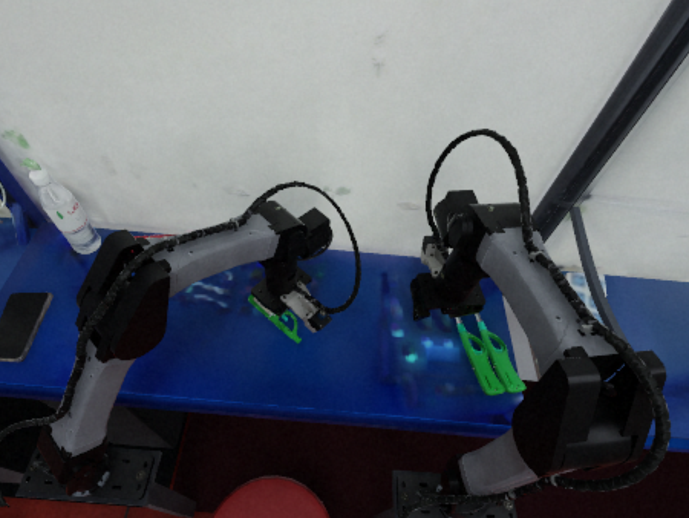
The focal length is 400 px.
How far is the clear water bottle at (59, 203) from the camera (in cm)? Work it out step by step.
Actual size ≈ 23.4 cm
Opposite edges: (26, 159), (94, 251)
Size in pixels = √((94 − 26)² + (251 − 159)²) = 114 px
Depth = focal length × actual size ÷ size in pixels = 400 × 23.4 ÷ 114 = 82.1 cm
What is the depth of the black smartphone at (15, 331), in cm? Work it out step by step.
Actual size ≈ 14.9 cm
Opposite edges: (2, 361), (33, 292)
Size in pixels = √((33 − 2)² + (361 − 292)²) = 76 px
Depth = focal length × actual size ÷ size in pixels = 400 × 14.9 ÷ 76 = 78.4 cm
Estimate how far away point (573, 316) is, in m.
0.379
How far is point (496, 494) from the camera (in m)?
0.525
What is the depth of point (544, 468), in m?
0.369
